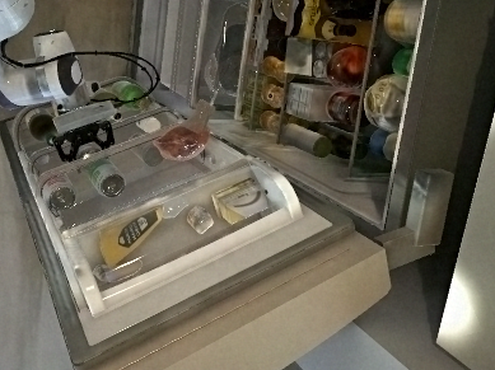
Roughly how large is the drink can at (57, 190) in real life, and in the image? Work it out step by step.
Physical span ≈ 7.5 cm
Opposite edges: (52, 179), (67, 209)
Span in the image = √((67 − 52)² + (209 − 179)²) = 34 px
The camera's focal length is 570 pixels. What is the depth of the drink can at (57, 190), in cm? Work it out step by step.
Distance from the camera = focal length × physical span ÷ span in the image = 570 × 7.5 ÷ 34 = 125.7 cm
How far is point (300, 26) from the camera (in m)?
1.417
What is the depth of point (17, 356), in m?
2.493
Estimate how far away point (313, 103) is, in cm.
143.7
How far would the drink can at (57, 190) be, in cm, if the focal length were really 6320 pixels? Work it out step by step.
Distance from the camera = focal length × physical span ÷ span in the image = 6320 × 7.5 ÷ 34 = 1394.1 cm
